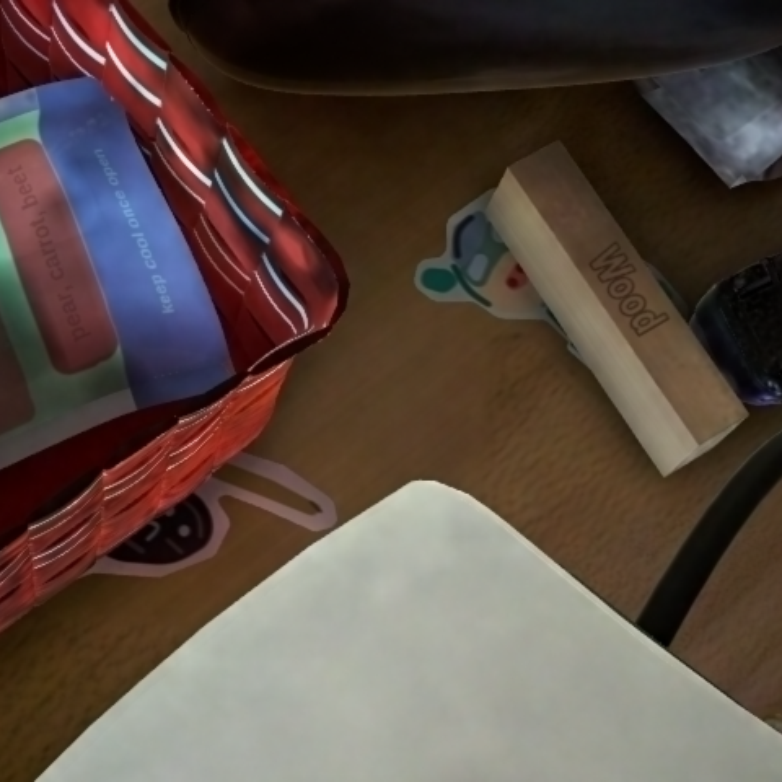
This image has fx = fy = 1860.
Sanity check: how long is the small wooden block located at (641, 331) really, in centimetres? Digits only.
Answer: 8
